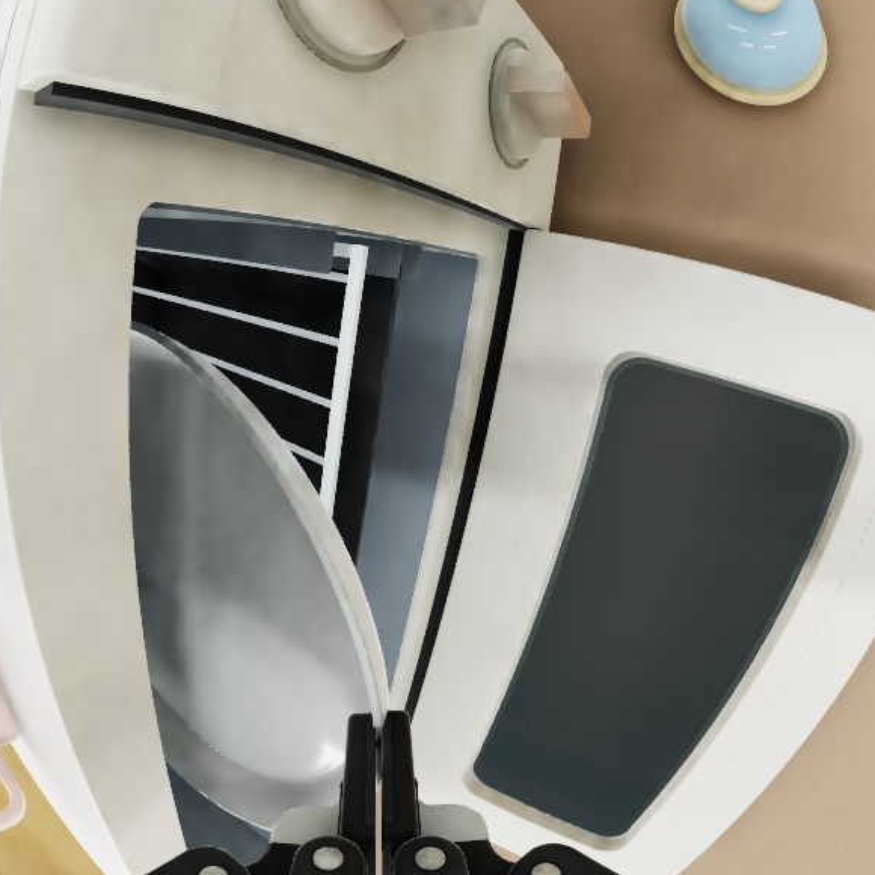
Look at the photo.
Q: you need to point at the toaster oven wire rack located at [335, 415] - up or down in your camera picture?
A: up
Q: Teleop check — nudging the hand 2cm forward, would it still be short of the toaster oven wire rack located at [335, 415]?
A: yes
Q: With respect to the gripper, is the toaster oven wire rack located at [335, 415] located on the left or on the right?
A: left
